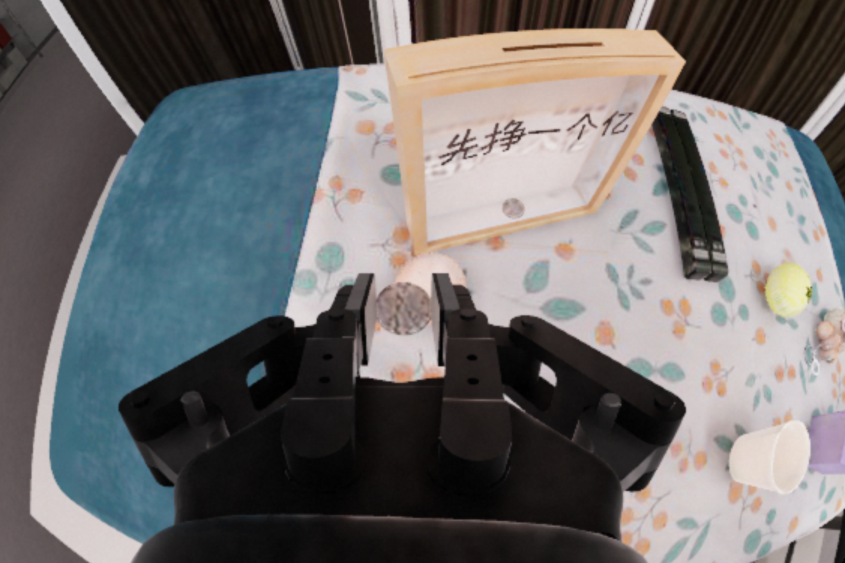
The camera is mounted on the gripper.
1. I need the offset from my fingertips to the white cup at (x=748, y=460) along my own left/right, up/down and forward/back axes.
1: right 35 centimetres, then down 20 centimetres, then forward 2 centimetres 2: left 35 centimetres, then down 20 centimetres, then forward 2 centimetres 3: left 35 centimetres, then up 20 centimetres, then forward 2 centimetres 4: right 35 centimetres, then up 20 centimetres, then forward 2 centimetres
1: right 35 centimetres, then down 20 centimetres, then forward 2 centimetres
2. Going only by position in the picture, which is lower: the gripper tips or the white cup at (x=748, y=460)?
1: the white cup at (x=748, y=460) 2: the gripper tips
1: the white cup at (x=748, y=460)
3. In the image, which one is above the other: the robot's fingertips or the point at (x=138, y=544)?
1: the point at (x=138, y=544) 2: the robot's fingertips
2: the robot's fingertips
